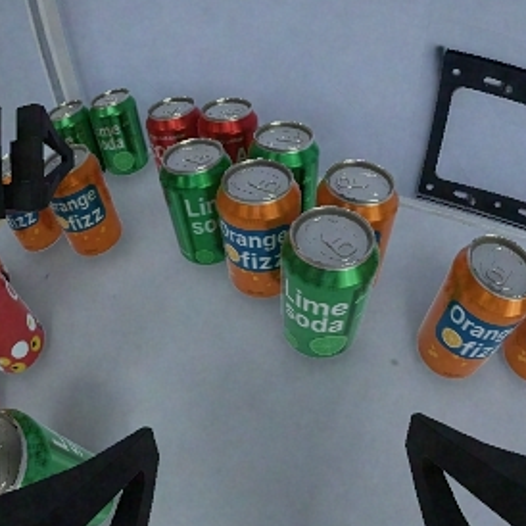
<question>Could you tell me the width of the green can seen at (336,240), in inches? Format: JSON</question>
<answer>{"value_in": 2.4}</answer>
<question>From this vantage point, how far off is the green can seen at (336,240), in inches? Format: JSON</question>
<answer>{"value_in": 8.9}</answer>
